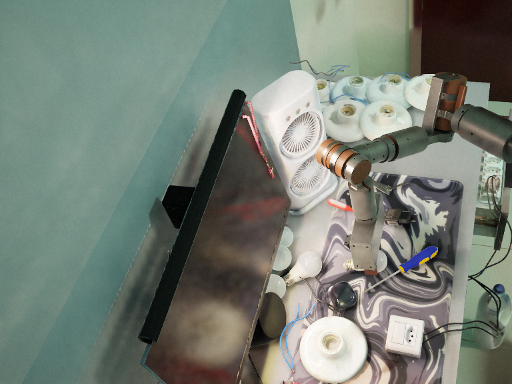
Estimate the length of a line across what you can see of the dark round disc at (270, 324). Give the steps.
Physical size ≈ 10.7 cm
Edges: (265, 343), (279, 296)
Apparent size = √((279 - 265)² + (343 - 296)²) = 49 px
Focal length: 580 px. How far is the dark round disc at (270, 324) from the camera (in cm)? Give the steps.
Depth = focal length · physical size / apparent size = 580 · 10.7 / 49 = 126.7 cm
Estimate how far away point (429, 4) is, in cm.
226.6
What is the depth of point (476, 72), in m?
2.452
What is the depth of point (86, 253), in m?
0.835
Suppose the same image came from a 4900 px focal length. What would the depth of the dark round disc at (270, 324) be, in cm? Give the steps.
Depth = focal length · physical size / apparent size = 4900 · 10.7 / 49 = 1070.0 cm
